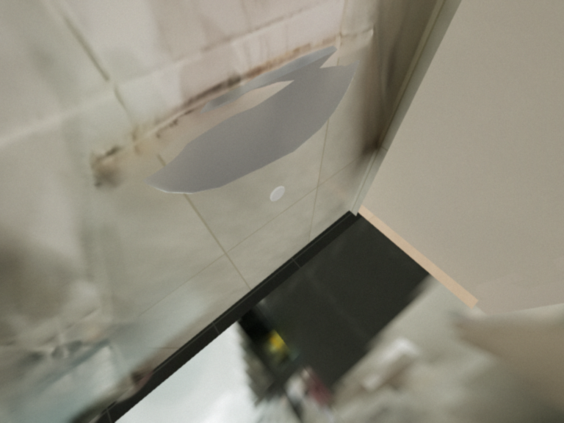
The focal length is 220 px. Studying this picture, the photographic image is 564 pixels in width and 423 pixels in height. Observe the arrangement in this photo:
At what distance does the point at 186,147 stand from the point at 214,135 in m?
0.04

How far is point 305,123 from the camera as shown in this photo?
0.41m

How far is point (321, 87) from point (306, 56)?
6.9 centimetres

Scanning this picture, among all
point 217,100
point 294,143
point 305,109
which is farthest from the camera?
point 294,143

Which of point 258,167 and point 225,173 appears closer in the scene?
point 225,173

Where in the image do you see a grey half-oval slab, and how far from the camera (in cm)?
[255, 150], 36.9 cm

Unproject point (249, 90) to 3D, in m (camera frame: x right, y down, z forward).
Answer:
(-0.043, -0.157, 0.291)

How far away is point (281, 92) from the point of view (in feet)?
1.08

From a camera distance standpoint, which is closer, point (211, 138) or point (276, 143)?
point (211, 138)

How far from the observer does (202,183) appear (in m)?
0.34

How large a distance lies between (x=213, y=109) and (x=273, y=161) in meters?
0.16

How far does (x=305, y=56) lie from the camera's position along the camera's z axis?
313 mm

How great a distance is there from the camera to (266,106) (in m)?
0.33

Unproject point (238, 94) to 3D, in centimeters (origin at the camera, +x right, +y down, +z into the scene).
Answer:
(-5.6, -14.9, 28.4)

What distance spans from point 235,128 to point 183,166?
8.9 centimetres

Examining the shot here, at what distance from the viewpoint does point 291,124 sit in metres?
0.39

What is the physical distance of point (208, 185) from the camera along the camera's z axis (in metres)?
0.36

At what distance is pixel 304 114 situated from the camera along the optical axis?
0.39 metres
